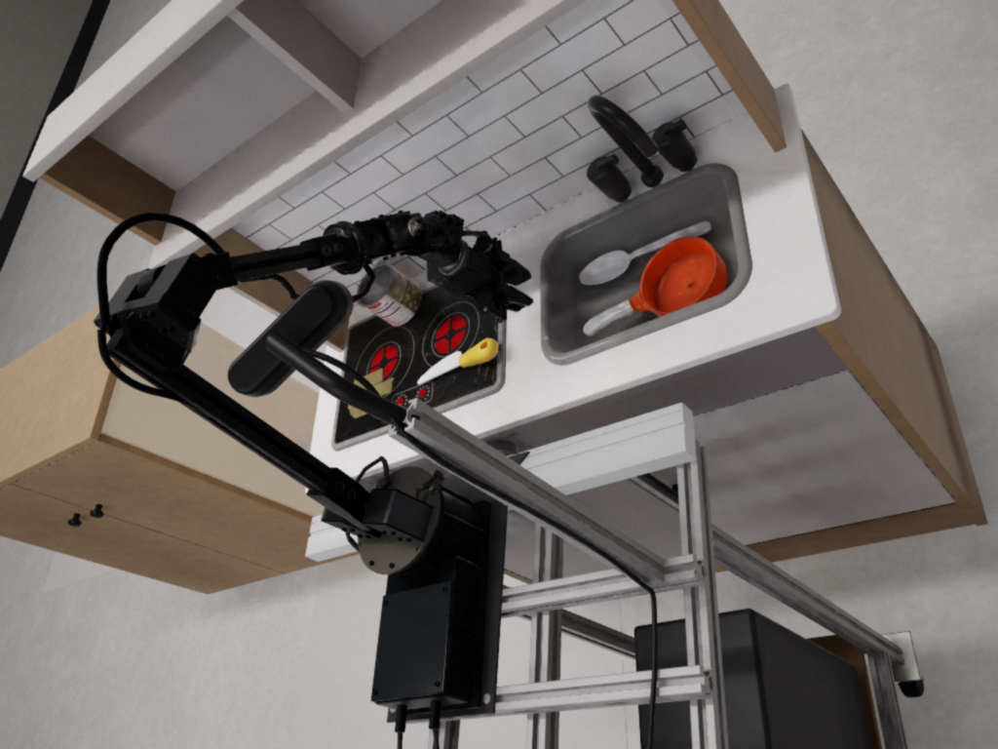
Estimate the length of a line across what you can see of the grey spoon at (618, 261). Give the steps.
Physical span ≈ 14.3 cm
Opposite edges: (580, 281), (690, 226)
Span in pixels = √((690 − 580)² + (281 − 226)²) = 123 px
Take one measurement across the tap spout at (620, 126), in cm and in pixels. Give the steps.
Physical span ≈ 8.0 cm
Opposite edges: (593, 95), (648, 158)
Span in pixels = √((648 − 593)² + (158 − 95)²) = 84 px
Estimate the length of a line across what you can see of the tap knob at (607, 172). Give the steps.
Physical span ≈ 5.0 cm
Opposite edges: (594, 159), (626, 192)
Span in pixels = √((626 − 594)² + (192 − 159)²) = 46 px
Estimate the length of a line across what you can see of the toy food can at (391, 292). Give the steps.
Physical span ≈ 6.3 cm
Opposite edges: (378, 316), (403, 274)
Span in pixels = √((403 − 378)² + (316 − 274)²) = 49 px
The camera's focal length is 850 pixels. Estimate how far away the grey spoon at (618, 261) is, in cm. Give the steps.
Distance from the camera = focal length × physical span / span in pixels = 850 × 14.3 / 123 = 98.8 cm
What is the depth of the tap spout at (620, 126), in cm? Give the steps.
Distance from the camera = focal length × physical span / span in pixels = 850 × 8.0 / 84 = 81.0 cm
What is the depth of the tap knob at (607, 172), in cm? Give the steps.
Distance from the camera = focal length × physical span / span in pixels = 850 × 5.0 / 46 = 92.4 cm
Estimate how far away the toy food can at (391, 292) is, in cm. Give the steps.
Distance from the camera = focal length × physical span / span in pixels = 850 × 6.3 / 49 = 109.3 cm
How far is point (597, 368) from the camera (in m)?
0.862
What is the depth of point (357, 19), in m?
0.803
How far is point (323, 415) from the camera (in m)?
1.134
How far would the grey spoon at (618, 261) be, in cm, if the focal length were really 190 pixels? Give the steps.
Distance from the camera = focal length × physical span / span in pixels = 190 × 14.3 / 123 = 22.1 cm
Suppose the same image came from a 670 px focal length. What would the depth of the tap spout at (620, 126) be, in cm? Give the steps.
Distance from the camera = focal length × physical span / span in pixels = 670 × 8.0 / 84 = 63.8 cm
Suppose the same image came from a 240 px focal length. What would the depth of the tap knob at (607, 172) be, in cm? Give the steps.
Distance from the camera = focal length × physical span / span in pixels = 240 × 5.0 / 46 = 26.1 cm
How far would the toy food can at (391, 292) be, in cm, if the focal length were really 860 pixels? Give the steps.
Distance from the camera = focal length × physical span / span in pixels = 860 × 6.3 / 49 = 110.6 cm
